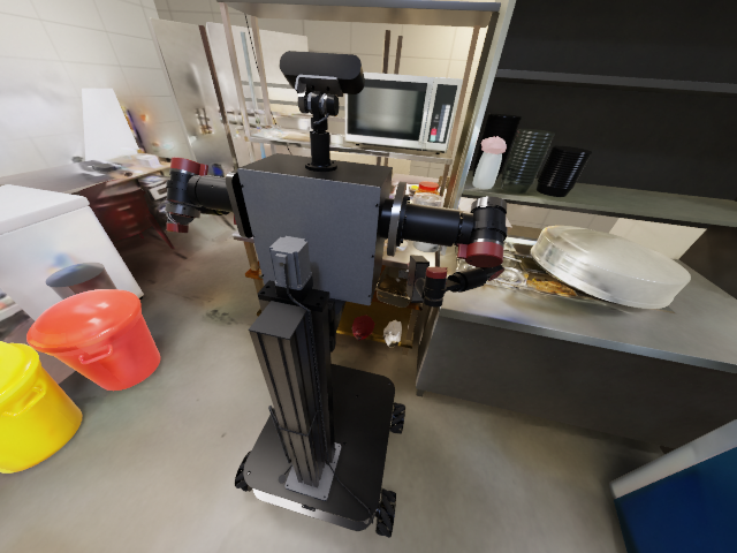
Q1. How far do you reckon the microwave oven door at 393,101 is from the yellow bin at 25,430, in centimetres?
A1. 220.4 cm

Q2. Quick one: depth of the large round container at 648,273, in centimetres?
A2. 107.1 cm

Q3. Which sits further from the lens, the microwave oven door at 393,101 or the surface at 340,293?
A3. the microwave oven door at 393,101

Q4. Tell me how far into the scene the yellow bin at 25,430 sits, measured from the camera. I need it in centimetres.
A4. 112.4 cm

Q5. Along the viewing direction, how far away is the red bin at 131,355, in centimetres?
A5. 145.4 cm

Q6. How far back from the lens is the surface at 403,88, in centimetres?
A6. 113.7 cm

